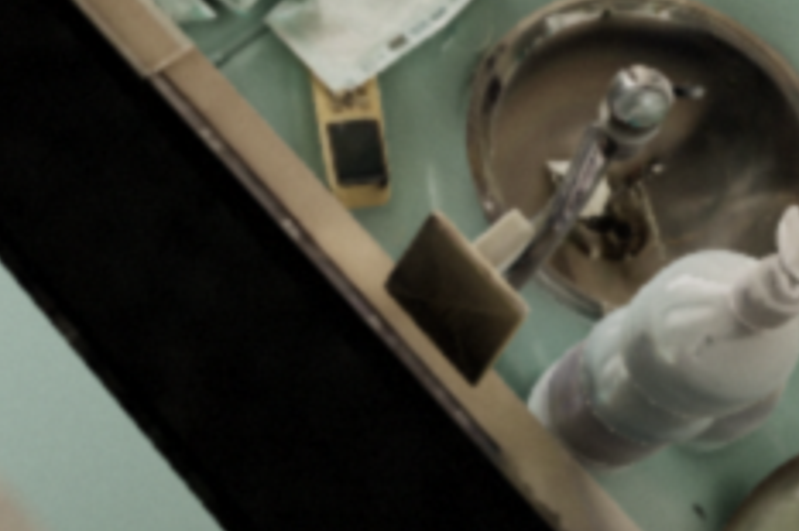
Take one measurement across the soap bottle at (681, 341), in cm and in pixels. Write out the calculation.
Physical size ~ 8.1 cm
Endpoints: (648, 281), (723, 417)
Size in pixels = sqrt((723 - 648)**2 + (417 - 281)**2) = 155 px
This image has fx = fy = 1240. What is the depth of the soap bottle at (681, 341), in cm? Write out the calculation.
Depth = focal length * physical size / size in pixels = 1240 * 8.1 / 155 = 64.8 cm
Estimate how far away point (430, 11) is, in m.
0.926
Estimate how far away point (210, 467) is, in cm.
157.6
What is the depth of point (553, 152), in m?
1.041
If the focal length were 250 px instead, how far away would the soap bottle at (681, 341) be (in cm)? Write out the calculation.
Depth = focal length * physical size / size in pixels = 250 * 8.1 / 155 = 13.1 cm
